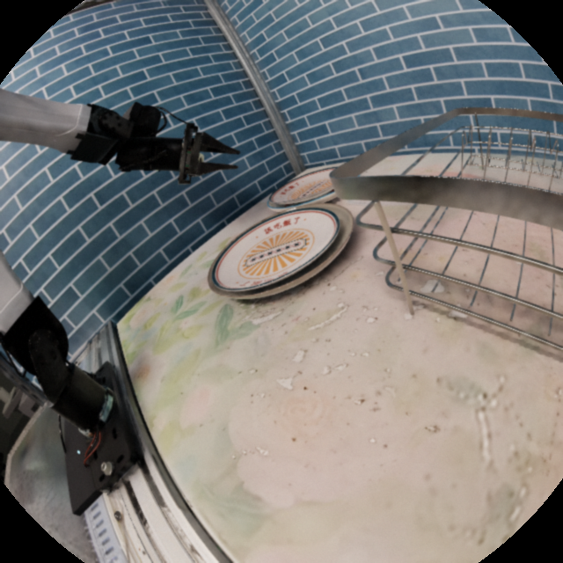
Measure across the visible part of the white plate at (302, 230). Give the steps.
Real size: about 17.9 cm
Edge pixels: (212, 280), (338, 217)
Size in pixels = sqrt((338 - 212)^2 + (280 - 217)^2) = 141 px
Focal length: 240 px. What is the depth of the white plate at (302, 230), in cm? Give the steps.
Distance from the camera = focal length * real size / size in pixels = 240 * 17.9 / 141 = 30.5 cm
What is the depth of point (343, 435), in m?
0.119
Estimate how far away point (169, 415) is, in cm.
18.4
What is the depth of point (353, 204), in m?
0.359
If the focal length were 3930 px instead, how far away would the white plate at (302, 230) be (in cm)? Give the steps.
Distance from the camera = focal length * real size / size in pixels = 3930 * 17.9 / 141 = 498.9 cm
